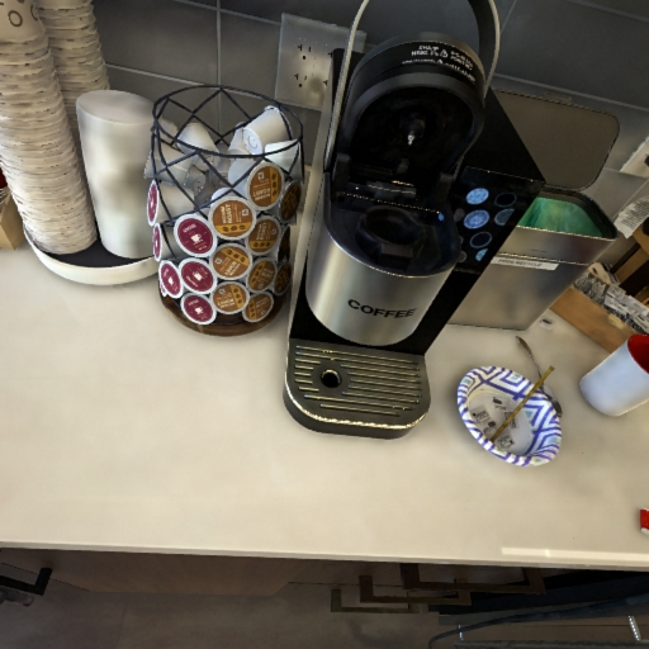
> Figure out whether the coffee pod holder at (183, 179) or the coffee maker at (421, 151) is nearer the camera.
The coffee maker is closer to the camera.
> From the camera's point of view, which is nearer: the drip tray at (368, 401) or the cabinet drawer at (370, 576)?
That's the drip tray.
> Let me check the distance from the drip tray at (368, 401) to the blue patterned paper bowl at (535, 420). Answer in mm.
It's about 269 millimetres.
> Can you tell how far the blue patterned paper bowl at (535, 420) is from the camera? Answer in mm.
Roughly 584 millimetres from the viewpoint.
